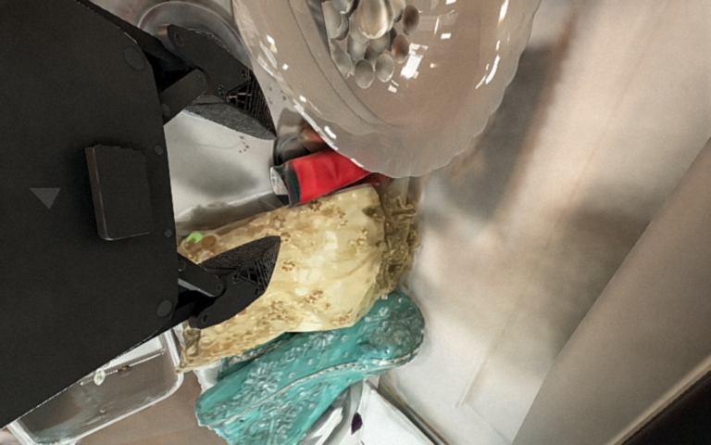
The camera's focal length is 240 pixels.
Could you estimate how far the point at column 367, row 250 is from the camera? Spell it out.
Three hundred fourteen millimetres

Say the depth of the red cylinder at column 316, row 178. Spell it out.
Two hundred thirty-five millimetres

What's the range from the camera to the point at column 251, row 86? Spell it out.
One hundred thirty-three millimetres

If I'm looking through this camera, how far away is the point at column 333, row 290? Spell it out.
Three hundred four millimetres

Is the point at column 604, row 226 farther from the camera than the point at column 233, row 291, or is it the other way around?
The point at column 604, row 226

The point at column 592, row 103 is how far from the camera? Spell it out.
Two hundred twenty-five millimetres

